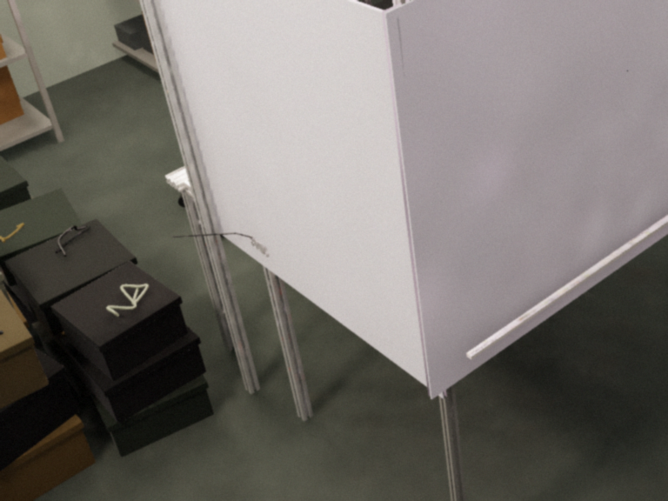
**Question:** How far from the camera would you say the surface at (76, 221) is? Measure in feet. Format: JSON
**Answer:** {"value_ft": 12.4}

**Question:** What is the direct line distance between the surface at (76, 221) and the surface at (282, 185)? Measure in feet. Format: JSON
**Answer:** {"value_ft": 4.8}

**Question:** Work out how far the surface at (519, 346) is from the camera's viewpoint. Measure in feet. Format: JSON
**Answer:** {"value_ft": 11.4}

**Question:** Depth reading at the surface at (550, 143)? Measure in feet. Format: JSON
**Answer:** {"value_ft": 7.4}

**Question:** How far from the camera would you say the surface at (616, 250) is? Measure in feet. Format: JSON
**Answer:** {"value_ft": 8.6}

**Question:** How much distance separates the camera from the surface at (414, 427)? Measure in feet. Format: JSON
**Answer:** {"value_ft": 10.6}

